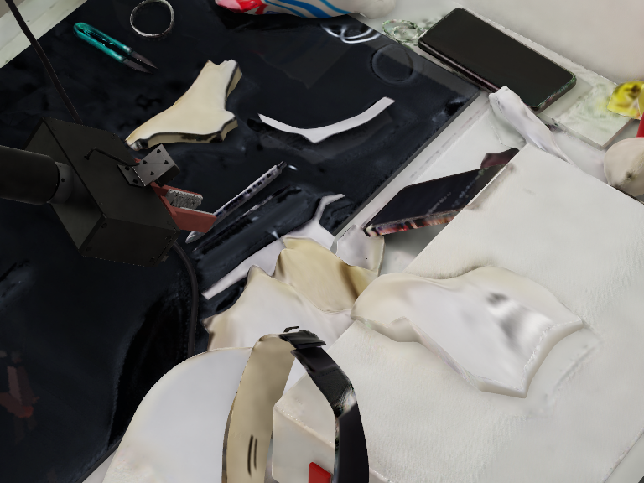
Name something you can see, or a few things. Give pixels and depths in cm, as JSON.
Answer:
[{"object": "flat black phone", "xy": [499, 59], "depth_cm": 195.8}, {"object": "sun visor", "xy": [165, 416], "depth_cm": 161.4}, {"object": "black cable", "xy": [15, 13], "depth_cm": 164.5}]

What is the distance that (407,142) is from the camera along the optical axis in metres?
1.892

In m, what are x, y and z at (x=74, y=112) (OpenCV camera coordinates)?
(-0.235, -0.122, 1.764)

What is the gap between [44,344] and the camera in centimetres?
171.8

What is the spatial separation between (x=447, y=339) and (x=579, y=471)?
16.1 cm

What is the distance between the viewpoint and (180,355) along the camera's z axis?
1.714 m

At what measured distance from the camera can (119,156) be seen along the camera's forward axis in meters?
1.678

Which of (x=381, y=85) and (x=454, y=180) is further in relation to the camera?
(x=381, y=85)

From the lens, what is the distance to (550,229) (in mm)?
1680

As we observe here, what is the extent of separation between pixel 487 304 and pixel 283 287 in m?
0.217

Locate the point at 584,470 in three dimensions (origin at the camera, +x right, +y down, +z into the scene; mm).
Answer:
(215, 187, 1517)

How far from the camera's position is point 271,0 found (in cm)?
195.5

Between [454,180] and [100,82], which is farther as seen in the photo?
[100,82]

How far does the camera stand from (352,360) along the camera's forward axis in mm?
1581

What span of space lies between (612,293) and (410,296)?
182mm

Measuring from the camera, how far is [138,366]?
5.591 feet

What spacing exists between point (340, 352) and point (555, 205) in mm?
261

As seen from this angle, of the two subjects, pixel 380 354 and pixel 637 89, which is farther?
pixel 637 89
